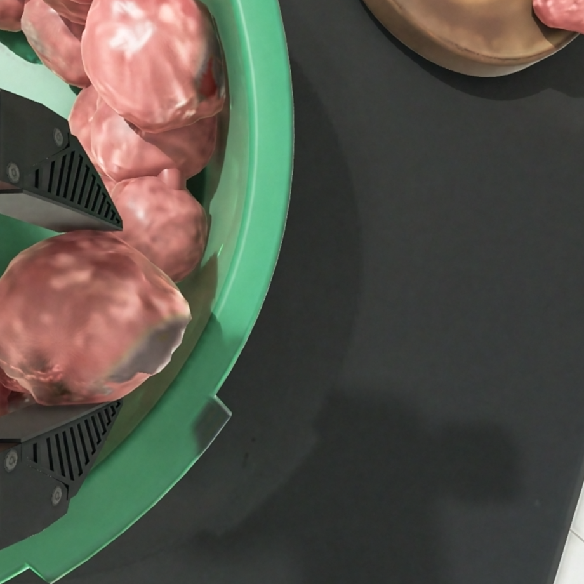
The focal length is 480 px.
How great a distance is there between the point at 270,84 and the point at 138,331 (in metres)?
0.122

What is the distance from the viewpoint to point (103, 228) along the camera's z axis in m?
0.188

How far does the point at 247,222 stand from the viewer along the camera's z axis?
0.216m

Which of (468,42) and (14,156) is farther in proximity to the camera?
(468,42)

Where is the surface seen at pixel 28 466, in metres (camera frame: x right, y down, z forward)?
(-0.072, 0.048, 0.131)

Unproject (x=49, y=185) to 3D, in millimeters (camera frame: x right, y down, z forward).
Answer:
(-74, -32, 144)

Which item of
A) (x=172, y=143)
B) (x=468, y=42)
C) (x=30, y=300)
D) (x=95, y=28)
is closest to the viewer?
(x=30, y=300)

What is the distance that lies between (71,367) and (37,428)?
2.5cm

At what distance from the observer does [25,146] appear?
0.432 ft

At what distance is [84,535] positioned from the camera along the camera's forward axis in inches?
8.49

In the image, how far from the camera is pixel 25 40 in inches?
12.72

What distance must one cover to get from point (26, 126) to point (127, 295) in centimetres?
5.9

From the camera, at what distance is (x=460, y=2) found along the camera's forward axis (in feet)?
1.103

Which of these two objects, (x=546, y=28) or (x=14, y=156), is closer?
(x=14, y=156)

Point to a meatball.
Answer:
[92,284]

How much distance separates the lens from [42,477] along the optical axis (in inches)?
5.42

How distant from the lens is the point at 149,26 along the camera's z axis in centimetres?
20.8

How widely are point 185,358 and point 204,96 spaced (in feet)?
0.419
